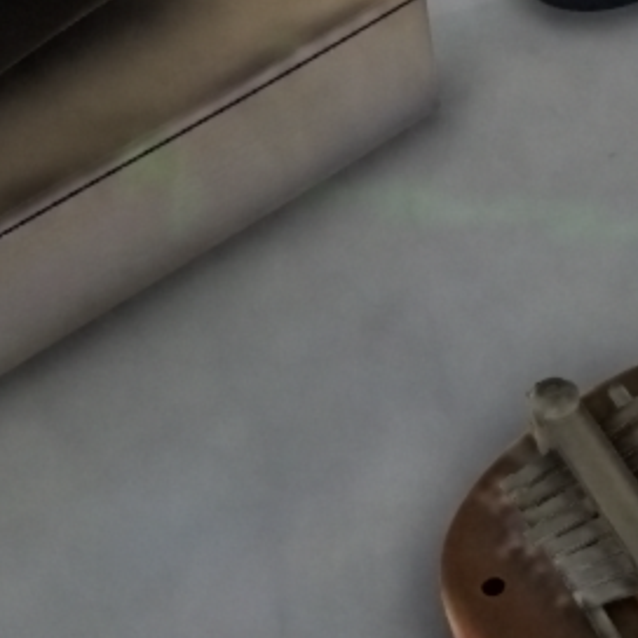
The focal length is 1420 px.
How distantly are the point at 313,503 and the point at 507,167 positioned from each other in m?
0.083

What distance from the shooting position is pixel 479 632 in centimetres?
16.0

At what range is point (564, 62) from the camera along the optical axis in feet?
0.926

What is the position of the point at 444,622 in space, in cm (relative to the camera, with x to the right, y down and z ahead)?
(1.6, 4.0, 18.5)

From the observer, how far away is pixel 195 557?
20.4cm

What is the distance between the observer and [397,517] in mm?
201

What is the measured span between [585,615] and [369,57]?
132 millimetres

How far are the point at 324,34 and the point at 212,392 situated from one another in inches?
2.63

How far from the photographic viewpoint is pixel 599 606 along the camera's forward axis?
0.154 meters

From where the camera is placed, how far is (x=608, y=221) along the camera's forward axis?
241 mm

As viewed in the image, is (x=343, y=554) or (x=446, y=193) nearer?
(x=343, y=554)

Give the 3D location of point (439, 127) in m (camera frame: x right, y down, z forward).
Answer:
(0.023, -0.037, 0.274)

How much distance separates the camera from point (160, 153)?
242 millimetres

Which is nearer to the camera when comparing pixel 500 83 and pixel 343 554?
pixel 343 554

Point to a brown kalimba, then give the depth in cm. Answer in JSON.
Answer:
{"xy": [636, 528], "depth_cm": 15.7}

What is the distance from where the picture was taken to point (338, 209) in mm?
261

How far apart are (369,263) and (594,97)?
0.060 m
